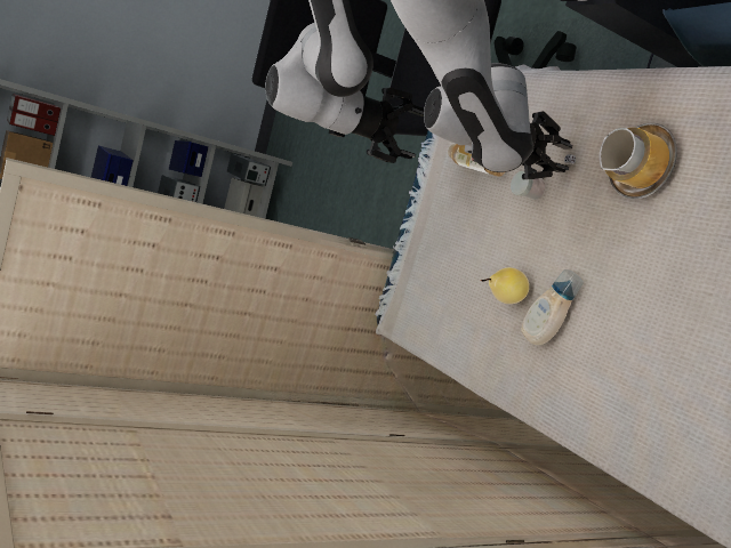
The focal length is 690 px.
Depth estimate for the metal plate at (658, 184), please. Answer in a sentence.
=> The depth is 4.0 ft.
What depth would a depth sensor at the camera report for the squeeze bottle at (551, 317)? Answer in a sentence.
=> I'd estimate 4.3 ft.
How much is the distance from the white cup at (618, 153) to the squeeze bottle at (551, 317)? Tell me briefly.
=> Around 1.1 ft, point to point.
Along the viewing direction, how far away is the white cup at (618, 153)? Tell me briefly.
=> Maybe 4.1 ft.
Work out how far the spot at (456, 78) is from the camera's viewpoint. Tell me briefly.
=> Looks like 3.2 ft.
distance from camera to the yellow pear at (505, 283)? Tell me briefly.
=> Somewhere near 4.6 ft.
